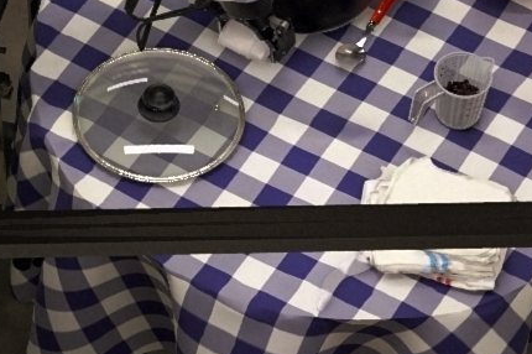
<question>Does the glass lid @ <162, 115> fit in 0.2 m of space side to side? Return a boolean.</question>
<answer>False</answer>
<question>From the camera, how far is the clear measuring cup @ <480, 74>? Answer in m. A rough figure will do.</question>
<answer>4.4</answer>
